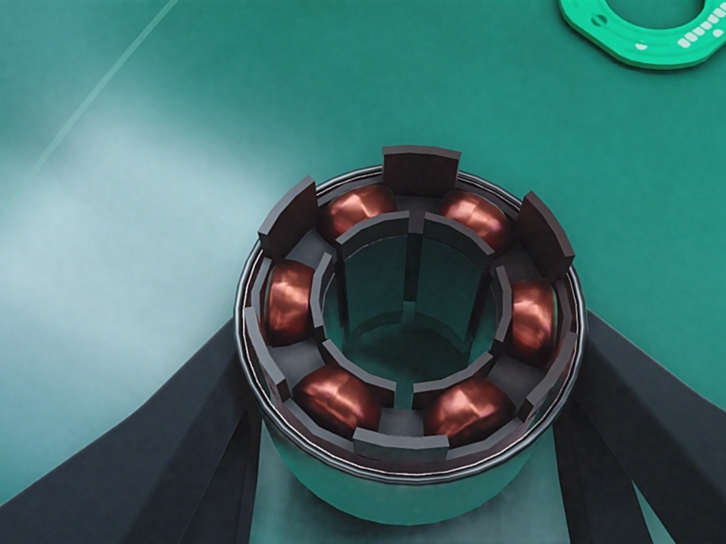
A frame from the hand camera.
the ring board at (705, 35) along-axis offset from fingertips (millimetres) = 80
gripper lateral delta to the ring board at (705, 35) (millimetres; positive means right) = 68
